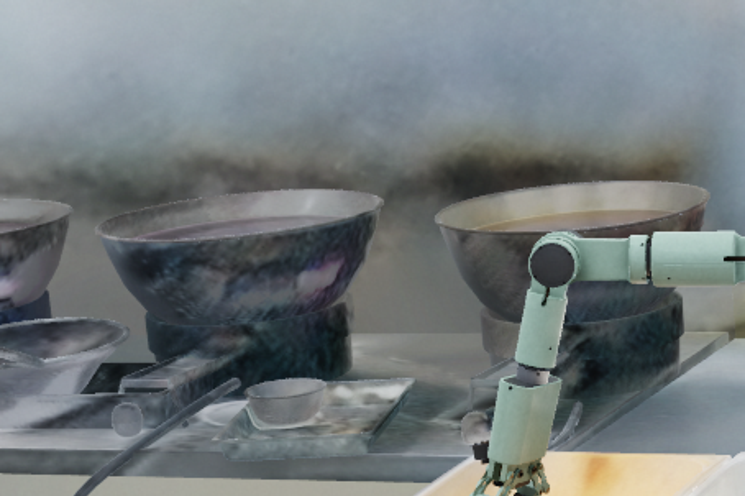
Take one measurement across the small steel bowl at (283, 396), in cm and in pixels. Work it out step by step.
Physical span ~ 10.9 cm
Opposite edges: (251, 405), (322, 398)
Span in the image = sqrt((322 - 251)**2 + (405 - 398)**2) = 71 px
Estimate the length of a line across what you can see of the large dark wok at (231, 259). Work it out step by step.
Physical span ~ 40.8 cm
Opposite edges: (116, 271), (370, 245)
Span in the image = sqrt((370 - 116)**2 + (271 - 245)**2) = 255 px
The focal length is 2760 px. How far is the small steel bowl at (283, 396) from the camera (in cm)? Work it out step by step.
Distance = focal length * physical span / span in the image = 2760 * 10.9 / 71 = 423.7 cm
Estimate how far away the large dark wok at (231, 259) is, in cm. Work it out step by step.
Distance = focal length * physical span / span in the image = 2760 * 40.8 / 255 = 441.6 cm
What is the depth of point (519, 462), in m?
3.155
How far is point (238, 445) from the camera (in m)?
3.994
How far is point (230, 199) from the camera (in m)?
4.755
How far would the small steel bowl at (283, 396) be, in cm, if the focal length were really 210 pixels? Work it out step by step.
Distance = focal length * physical span / span in the image = 210 * 10.9 / 71 = 32.2 cm
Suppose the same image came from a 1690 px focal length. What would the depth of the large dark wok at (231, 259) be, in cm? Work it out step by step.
Distance = focal length * physical span / span in the image = 1690 * 40.8 / 255 = 270.4 cm
